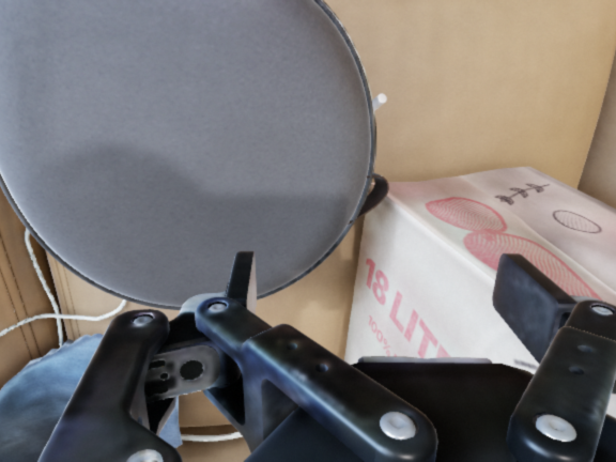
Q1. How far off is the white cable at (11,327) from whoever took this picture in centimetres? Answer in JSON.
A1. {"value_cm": 38.8}

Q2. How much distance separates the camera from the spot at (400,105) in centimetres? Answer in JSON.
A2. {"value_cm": 38.5}

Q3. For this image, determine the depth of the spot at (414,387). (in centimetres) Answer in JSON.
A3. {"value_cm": 8.7}

